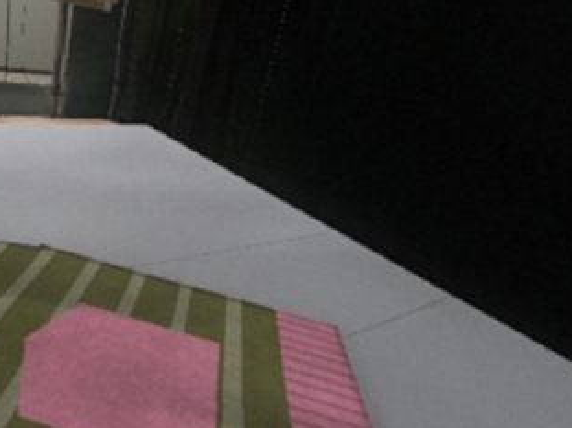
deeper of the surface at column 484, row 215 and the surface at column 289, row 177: the surface at column 289, row 177
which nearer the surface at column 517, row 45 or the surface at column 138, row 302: the surface at column 138, row 302
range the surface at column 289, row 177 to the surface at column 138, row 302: 46.2 inches
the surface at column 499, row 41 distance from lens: 41.7 inches
